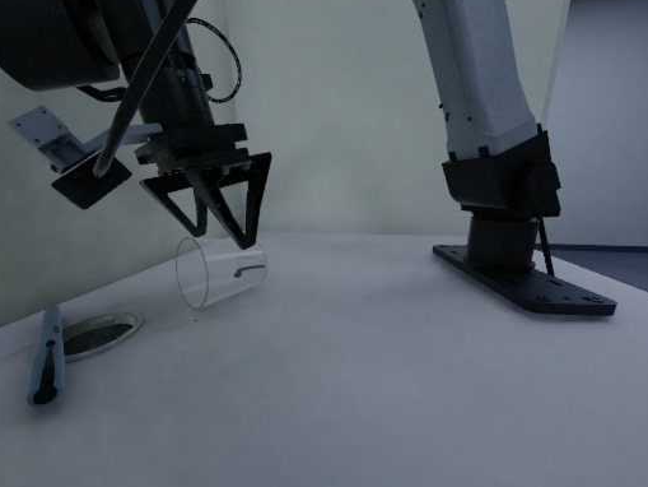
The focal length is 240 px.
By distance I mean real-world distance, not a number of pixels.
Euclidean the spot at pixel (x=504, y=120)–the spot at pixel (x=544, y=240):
14.4 cm
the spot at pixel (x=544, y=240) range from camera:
29.4 cm
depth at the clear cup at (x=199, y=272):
25.5 cm
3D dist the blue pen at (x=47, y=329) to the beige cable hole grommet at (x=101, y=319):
4.4 cm
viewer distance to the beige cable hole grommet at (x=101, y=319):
20.0 cm
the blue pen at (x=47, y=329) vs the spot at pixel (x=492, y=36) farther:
the spot at pixel (x=492, y=36)
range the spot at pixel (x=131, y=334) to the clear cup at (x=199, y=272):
8.9 cm
